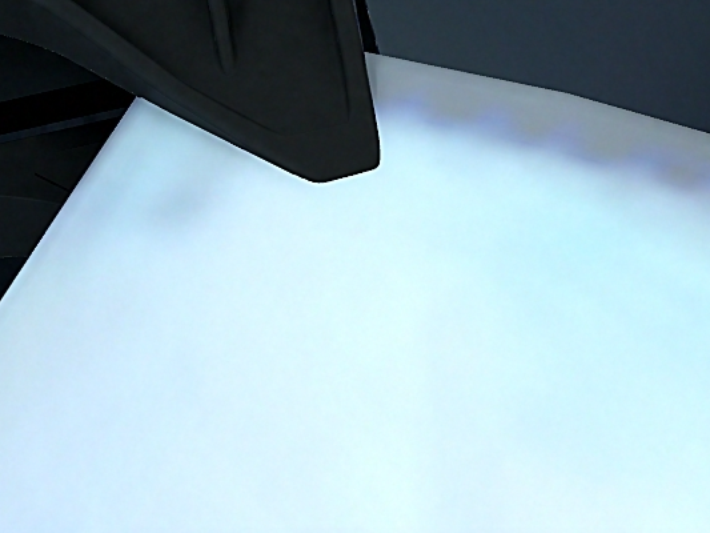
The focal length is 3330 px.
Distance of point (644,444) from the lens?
52.1 cm
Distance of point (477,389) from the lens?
53.5 cm
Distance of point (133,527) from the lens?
53.1 cm
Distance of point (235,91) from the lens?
58.6 cm
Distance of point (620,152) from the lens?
56.1 cm
